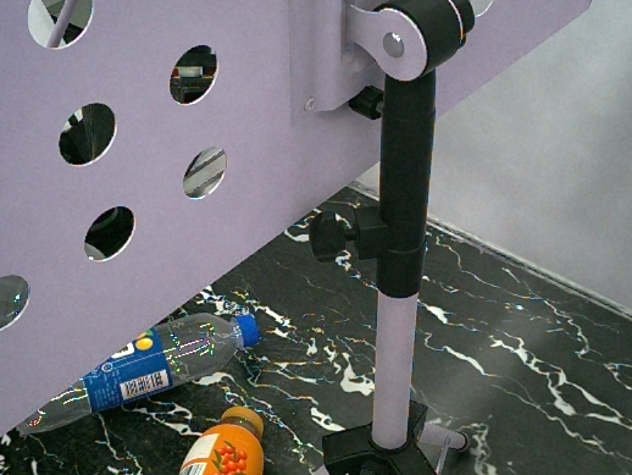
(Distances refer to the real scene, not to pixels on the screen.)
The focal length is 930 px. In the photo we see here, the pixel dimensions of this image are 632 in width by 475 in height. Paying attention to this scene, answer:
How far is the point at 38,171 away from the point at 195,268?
98 millimetres

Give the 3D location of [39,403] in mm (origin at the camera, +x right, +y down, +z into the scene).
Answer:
(-99, 59, 336)

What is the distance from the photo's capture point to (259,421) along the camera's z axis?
0.819 m

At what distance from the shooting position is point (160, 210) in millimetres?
332

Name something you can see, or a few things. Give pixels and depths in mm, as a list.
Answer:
- perforated tripod stand [402, 26]: 335 mm

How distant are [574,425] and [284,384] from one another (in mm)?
271

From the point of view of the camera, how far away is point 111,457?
83.5 centimetres

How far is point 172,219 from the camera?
1.115ft

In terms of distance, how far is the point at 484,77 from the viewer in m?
0.473

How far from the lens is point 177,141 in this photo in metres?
0.320

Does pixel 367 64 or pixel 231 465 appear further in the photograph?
pixel 231 465

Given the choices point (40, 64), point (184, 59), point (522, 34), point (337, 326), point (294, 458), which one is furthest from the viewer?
point (337, 326)

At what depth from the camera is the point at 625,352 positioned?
2.990 feet

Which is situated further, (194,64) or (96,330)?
(194,64)

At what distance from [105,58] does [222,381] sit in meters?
0.649

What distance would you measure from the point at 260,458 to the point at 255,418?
47mm

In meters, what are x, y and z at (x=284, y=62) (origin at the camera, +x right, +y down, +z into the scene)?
(-0.011, -0.064, 0.343)

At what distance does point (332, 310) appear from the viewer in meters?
0.964
